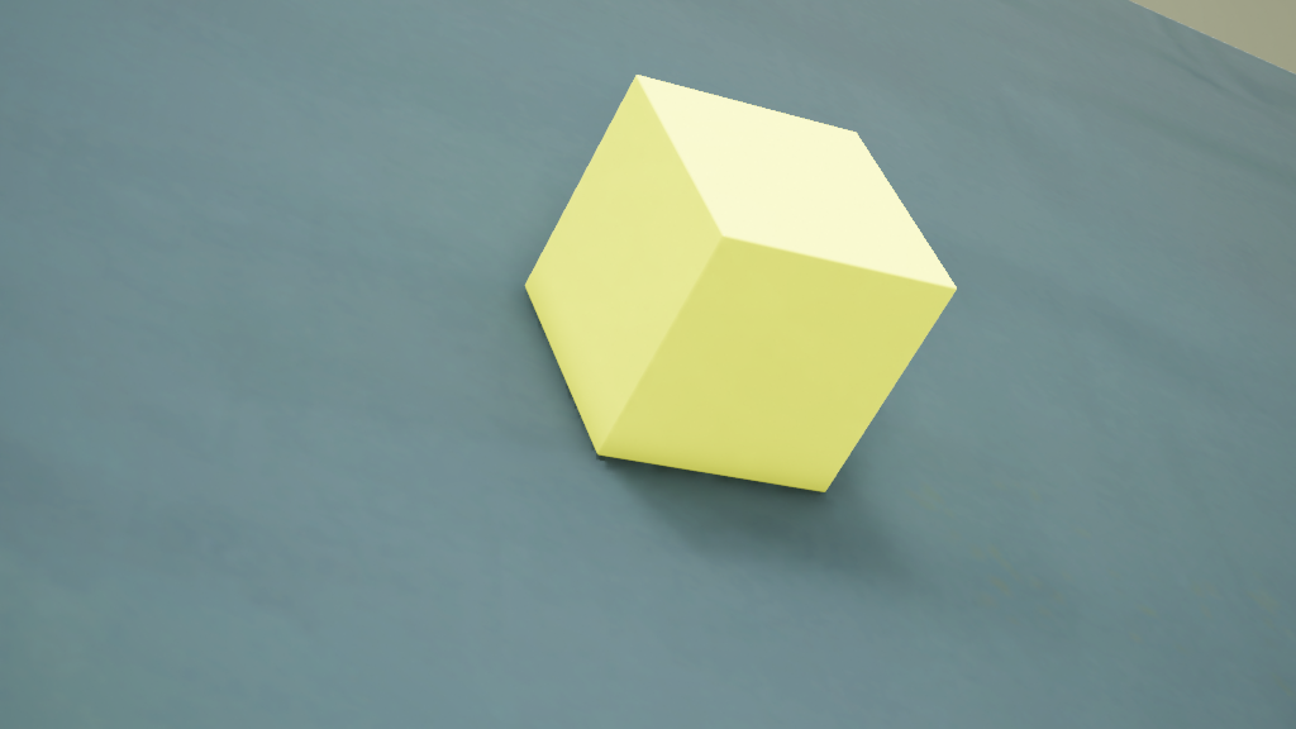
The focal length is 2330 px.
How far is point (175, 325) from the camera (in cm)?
31.1
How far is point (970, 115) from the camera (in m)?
0.503
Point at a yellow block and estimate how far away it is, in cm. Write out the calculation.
Position in the image: (735, 275)
Endpoints: (565, 208), (896, 383)
Span in the image = √((896 - 565)² + (383 - 208)²) = 374 px
Actual span ≈ 5.6 cm
Depth = focal length · actual span / span in the image = 2330 · 5.6 / 374 = 34.9 cm
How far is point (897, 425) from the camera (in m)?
0.380
